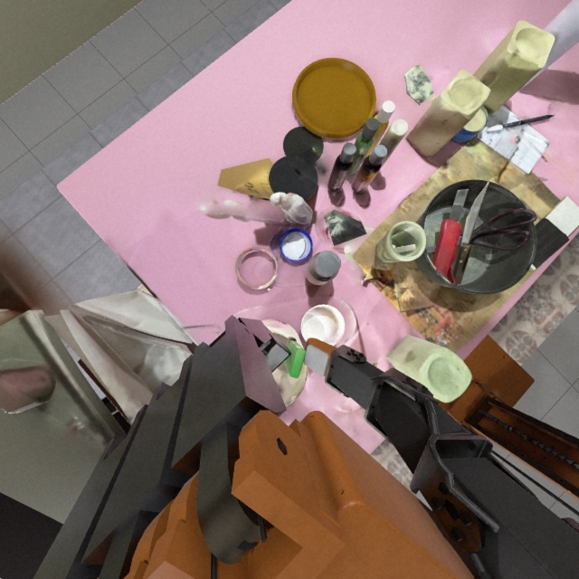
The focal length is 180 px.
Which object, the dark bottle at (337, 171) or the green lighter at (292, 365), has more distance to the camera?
The dark bottle
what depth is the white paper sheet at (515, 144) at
43.7 cm
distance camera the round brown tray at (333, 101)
42.8 cm
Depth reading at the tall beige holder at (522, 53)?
33.8 cm
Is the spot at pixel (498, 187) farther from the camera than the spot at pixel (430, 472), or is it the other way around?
The spot at pixel (498, 187)
